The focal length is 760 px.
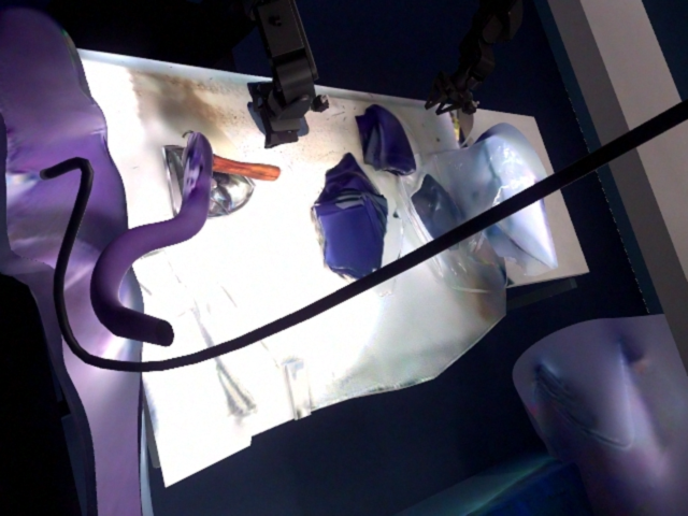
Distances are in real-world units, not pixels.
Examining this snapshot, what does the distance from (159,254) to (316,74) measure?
0.515m

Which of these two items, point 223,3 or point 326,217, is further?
point 223,3

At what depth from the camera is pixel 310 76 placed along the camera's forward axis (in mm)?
1335

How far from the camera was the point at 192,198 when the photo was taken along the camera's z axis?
134.5 centimetres

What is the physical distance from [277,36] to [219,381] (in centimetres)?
70.3

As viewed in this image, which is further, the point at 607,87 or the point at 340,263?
the point at 340,263

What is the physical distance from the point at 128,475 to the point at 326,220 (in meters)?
0.841

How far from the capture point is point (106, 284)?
43.54 inches

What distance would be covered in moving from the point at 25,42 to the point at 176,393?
2.398 feet

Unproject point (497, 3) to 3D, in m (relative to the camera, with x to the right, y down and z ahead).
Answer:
(0.423, -0.702, 2.088)

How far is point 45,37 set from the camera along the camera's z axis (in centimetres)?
147.1

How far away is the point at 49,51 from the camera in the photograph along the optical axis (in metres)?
1.461

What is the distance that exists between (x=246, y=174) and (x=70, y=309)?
1.810 feet

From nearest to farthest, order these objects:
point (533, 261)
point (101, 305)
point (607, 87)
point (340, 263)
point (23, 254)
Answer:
point (607, 87), point (101, 305), point (23, 254), point (340, 263), point (533, 261)

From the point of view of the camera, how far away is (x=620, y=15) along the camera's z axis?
999 millimetres

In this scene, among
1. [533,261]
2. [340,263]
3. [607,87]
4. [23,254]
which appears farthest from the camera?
[533,261]

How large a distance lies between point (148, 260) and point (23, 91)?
0.398 m

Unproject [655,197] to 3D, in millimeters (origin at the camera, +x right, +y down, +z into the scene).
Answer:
(356, -69, 864)

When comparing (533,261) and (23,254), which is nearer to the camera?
(23,254)

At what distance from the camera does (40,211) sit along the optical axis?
128.0cm

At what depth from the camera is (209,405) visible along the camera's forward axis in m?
1.532

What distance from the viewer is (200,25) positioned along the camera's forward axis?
217.0cm

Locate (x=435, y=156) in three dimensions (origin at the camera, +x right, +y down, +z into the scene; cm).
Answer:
(29.1, -32.2, 239.5)
